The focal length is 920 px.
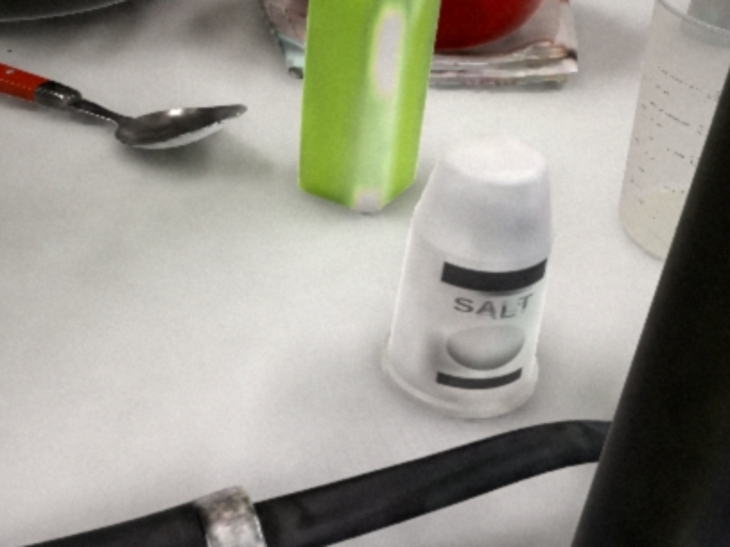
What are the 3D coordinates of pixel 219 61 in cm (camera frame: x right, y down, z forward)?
(-7.3, -10.6, 45.9)

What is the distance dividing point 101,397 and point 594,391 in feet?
0.467

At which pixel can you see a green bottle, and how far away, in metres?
[372, 45], 0.311 metres

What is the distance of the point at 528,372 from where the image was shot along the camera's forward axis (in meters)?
0.264

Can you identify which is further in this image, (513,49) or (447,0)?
(513,49)

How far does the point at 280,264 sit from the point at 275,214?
0.033 m

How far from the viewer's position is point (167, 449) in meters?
0.239

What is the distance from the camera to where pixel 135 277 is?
0.302 metres

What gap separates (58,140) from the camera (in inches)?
14.88

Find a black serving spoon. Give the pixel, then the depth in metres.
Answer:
[226, 533], 0.180 metres

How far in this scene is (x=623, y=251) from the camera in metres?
0.338

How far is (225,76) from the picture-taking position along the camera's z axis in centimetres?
44.5

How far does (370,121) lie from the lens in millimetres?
326

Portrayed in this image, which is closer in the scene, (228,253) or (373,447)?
(373,447)

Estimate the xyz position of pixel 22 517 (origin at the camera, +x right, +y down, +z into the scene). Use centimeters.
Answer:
(-8.3, 5.9, 21.7)

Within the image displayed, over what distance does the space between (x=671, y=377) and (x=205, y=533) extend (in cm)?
10.2

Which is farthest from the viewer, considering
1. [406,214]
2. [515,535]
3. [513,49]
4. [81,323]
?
[513,49]

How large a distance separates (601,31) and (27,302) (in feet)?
1.231

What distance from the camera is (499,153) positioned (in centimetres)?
23.7

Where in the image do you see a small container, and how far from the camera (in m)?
(481, 250), 0.233 m
